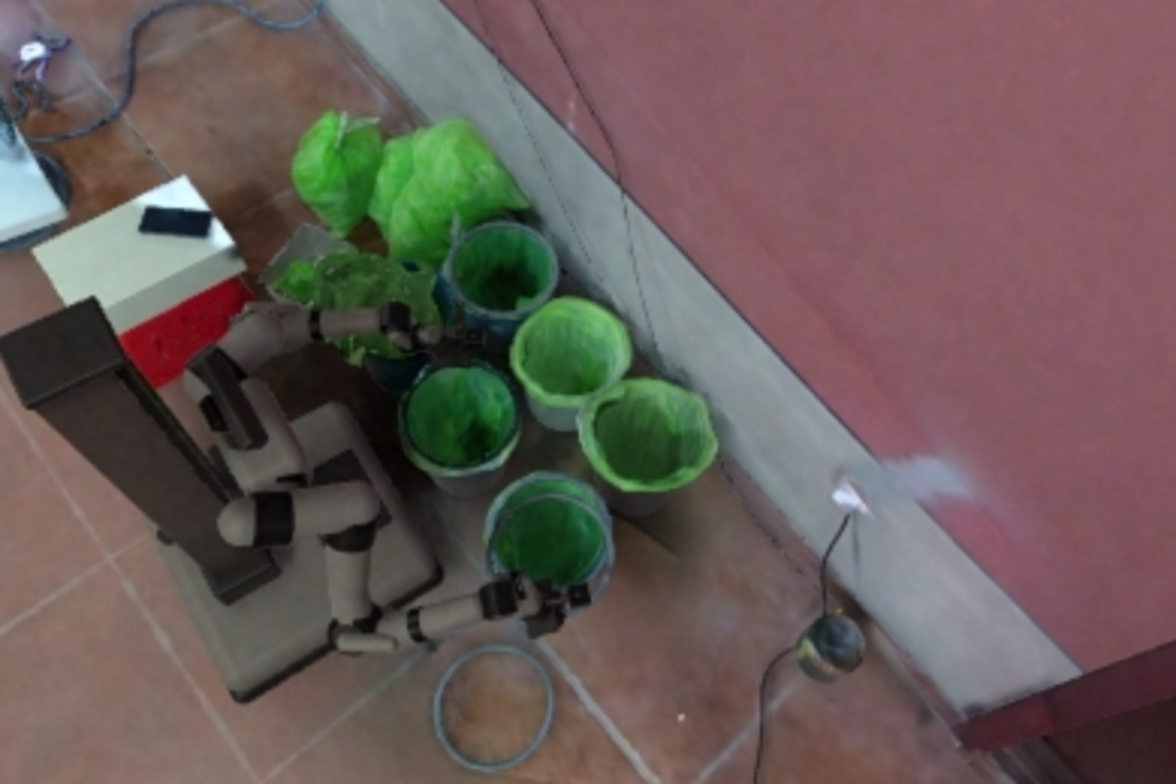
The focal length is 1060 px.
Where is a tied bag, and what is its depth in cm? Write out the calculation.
Pixel: (351, 152)
Opposite edges: (327, 225), (344, 111)
Size in pixels = sqrt((344 - 327)^2 + (225 - 111)^2) = 115 px
Physical size ≈ 30.5 cm
Depth = focal length * physical size / size in pixels = 1060 * 30.5 / 115 = 281.1 cm
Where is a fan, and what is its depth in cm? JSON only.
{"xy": [10, 188], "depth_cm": 255.8}
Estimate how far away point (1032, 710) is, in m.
2.089
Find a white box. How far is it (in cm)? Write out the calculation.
Pixel: (119, 257)
Opposite edges: (113, 208), (164, 310)
Size in pixels = sqrt((164 - 113)^2 + (310 - 208)^2) = 114 px
Physical size ≈ 25.8 cm
Depth = focal length * physical size / size in pixels = 1060 * 25.8 / 114 = 239.9 cm
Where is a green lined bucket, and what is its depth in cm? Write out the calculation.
Pixel: (625, 456)
Opposite edges: (627, 380), (669, 497)
Size in pixels = sqrt((669 - 627)^2 + (497 - 380)^2) = 124 px
Physical size ≈ 28.9 cm
Depth = focal length * physical size / size in pixels = 1060 * 28.9 / 124 = 247.0 cm
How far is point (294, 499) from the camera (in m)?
1.786
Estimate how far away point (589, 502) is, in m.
2.315
